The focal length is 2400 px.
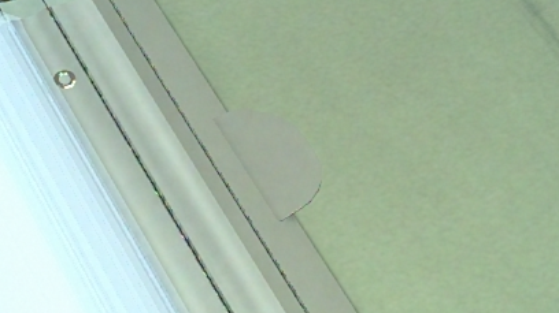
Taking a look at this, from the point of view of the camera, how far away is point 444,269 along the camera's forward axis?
12.92 inches

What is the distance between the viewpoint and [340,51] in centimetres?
36.0

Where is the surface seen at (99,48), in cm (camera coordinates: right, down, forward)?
(-2.7, -1.6, 36.4)

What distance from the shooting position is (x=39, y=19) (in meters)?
0.37

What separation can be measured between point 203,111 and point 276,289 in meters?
0.04

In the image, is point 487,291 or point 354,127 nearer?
point 487,291

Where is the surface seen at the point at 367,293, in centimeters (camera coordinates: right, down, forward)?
(1.2, 1.9, 32.6)

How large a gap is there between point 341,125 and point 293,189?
1.5cm

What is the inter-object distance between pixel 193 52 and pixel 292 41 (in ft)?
0.05

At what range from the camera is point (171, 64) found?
1.180 feet

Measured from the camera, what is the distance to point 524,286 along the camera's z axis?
32.5 centimetres

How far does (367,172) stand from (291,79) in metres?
0.02

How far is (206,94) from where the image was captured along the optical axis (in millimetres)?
355

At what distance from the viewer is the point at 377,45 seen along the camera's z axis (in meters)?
0.36

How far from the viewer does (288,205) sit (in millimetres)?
337

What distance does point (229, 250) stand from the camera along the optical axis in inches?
13.11

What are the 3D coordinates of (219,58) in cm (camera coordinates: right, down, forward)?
(-0.9, -1.5, 36.0)
